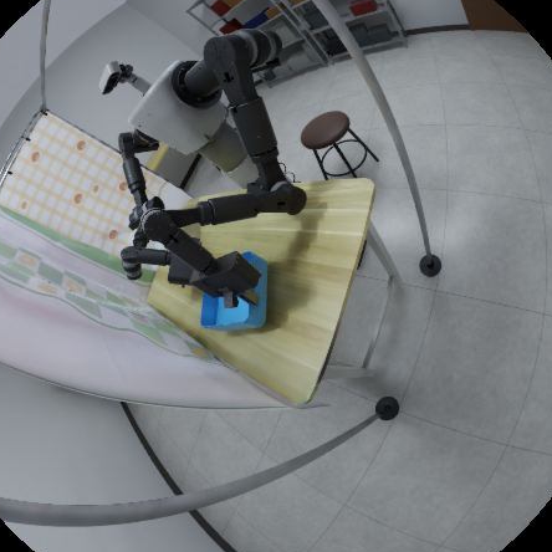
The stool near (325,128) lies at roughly one hundred twenty-one centimetres from the camera.
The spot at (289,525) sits ninety-four centimetres from the camera.
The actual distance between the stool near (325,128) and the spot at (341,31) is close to one hundred four centimetres.
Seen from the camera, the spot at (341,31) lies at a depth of twenty-six centimetres.
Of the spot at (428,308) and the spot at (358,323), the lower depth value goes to the spot at (428,308).
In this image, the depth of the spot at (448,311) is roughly ninety-six centimetres.
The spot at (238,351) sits sixty-seven centimetres from the camera.
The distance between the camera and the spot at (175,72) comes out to forty-nine centimetres.
